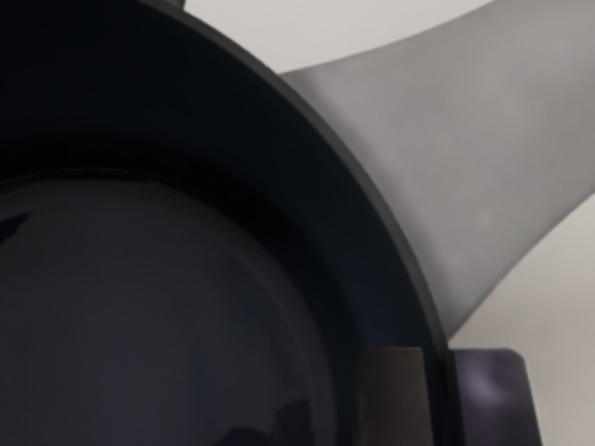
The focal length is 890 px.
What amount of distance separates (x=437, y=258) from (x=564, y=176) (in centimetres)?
1.8

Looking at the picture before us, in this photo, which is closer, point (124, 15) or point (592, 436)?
point (124, 15)

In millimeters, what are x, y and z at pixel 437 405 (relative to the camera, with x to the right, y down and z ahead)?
(15, 19, 94)

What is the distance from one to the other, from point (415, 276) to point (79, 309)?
3.78 inches

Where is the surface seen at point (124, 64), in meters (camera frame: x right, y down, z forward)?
(-0.023, -0.021, 0.120)

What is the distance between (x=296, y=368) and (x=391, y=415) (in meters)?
0.09

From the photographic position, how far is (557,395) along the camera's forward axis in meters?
0.20

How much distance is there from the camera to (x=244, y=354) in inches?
6.64

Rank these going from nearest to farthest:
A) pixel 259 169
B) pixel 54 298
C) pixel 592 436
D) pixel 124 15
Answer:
pixel 124 15 < pixel 259 169 < pixel 54 298 < pixel 592 436

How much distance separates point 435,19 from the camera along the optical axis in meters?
0.21

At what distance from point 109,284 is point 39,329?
0.60 inches

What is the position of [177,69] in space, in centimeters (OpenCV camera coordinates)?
(-1.5, -1.9, 11.2)

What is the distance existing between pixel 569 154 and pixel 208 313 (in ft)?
0.29

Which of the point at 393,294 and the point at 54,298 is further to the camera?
the point at 54,298

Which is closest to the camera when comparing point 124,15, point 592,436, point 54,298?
point 124,15

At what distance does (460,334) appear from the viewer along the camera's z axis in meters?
0.20

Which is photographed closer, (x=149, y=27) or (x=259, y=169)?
(x=149, y=27)

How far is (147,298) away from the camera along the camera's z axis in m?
0.17

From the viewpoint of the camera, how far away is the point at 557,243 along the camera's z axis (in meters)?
0.20

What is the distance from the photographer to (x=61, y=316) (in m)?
0.17

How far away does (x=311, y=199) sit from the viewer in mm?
126

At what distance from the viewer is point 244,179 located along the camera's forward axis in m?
0.16

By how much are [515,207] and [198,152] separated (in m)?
0.08
